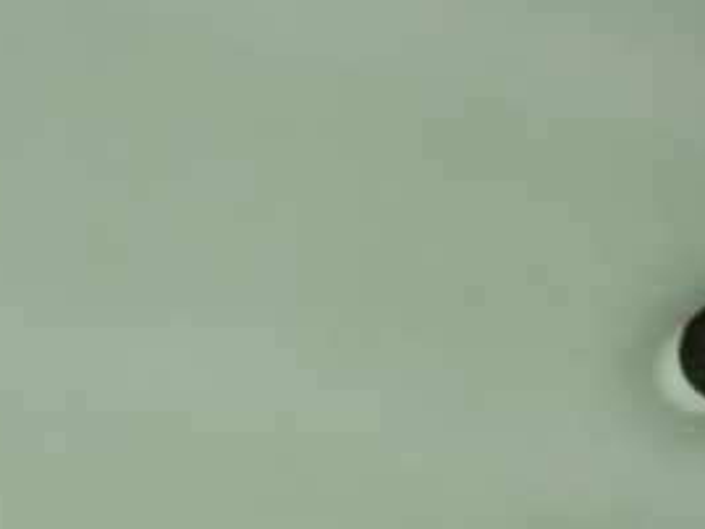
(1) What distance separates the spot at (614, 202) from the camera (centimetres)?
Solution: 18.4 cm
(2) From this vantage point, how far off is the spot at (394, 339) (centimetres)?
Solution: 18.4 cm
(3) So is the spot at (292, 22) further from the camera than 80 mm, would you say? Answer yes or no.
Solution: Yes
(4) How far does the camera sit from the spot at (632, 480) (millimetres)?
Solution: 182 mm
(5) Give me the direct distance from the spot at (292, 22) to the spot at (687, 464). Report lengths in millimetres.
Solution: 49 mm
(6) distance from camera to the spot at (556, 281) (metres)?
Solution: 0.184 m
